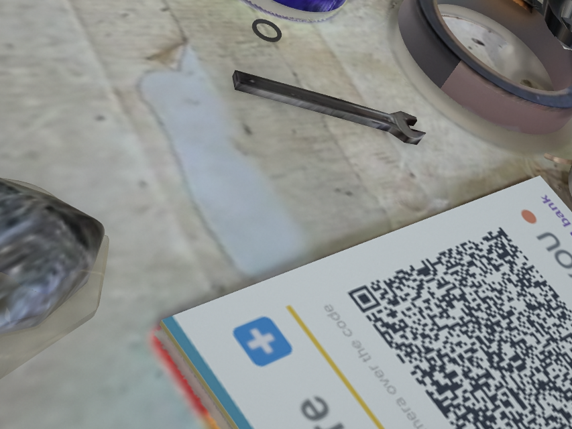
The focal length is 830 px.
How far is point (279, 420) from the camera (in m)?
0.261
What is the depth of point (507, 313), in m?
0.340
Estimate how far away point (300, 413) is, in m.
0.266
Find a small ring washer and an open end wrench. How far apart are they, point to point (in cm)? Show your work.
Small ring washer: pixel (258, 21), depth: about 39.4 cm
Open end wrench: pixel (281, 94), depth: about 36.3 cm
Difference in the image plane: about 4.2 cm
Depth difference = 39.4 - 36.3 = 3.1 cm
Distance = sqrt(difference in the image plane^2 + depth difference^2) = sqrt(4.2^2 + 3.1^2) = 5.2 cm
